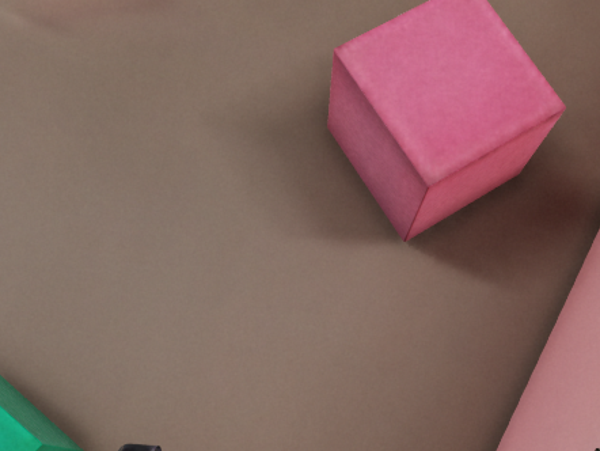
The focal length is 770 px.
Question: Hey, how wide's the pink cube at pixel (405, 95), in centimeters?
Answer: 8.2

